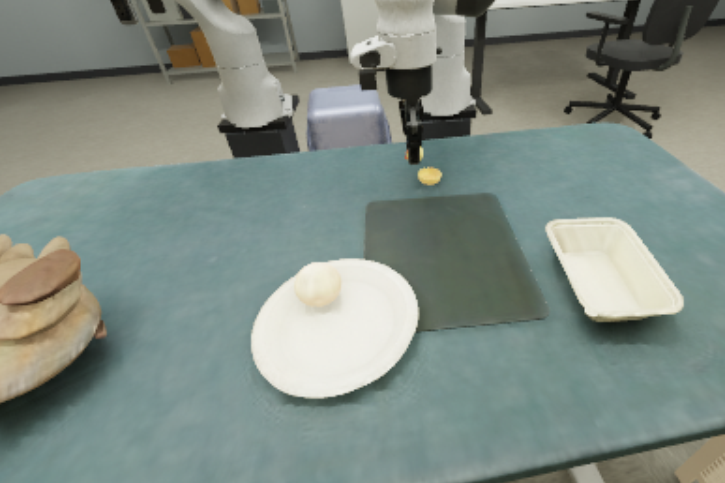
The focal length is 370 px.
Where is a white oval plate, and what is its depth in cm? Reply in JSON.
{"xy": [379, 317], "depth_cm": 48.9}
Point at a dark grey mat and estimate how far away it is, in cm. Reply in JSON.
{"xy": [484, 279], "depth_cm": 53.8}
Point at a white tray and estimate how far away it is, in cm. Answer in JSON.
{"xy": [619, 283], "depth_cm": 52.7}
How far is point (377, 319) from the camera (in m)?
0.487
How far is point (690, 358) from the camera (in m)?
0.437
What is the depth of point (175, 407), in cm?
41.0
